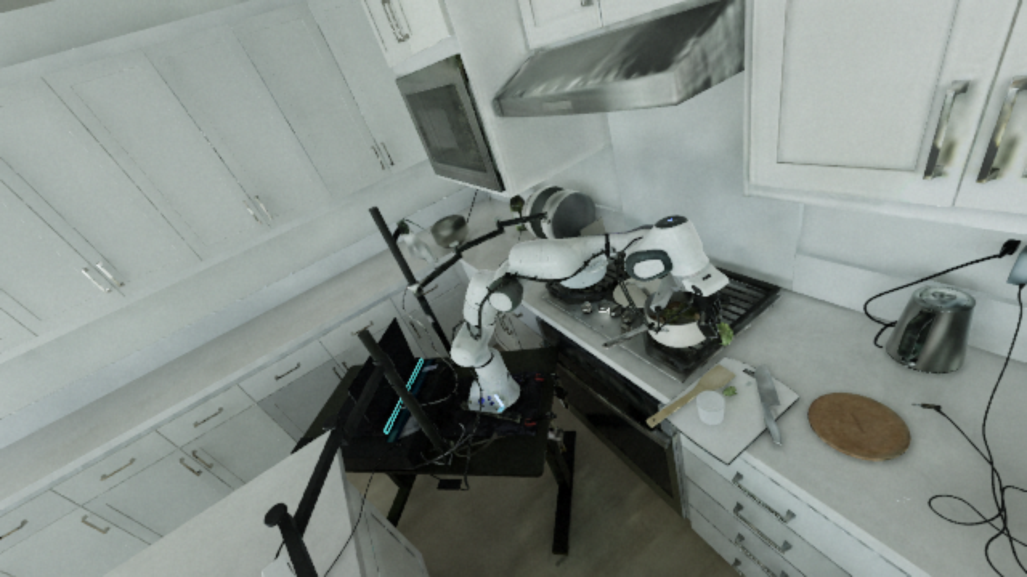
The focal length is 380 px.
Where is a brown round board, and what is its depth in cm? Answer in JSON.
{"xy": [868, 419], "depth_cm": 90.4}
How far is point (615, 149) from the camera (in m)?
1.675
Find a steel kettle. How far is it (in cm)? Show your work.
Pixel: (942, 314)
Opposite edges: (922, 369), (939, 285)
Size in the image = √((939 − 922)² + (369 − 285)²) = 86 px
Physical size ≈ 21.6 cm
Distance from the camera = focal length × physical size ÷ size in the image = 380 × 21.6 ÷ 86 = 95.4 cm
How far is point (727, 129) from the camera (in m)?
1.213
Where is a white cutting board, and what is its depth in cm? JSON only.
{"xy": [743, 406], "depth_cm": 102.6}
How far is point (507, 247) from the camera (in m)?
2.287
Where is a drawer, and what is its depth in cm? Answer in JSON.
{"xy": [767, 558], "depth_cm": 115.7}
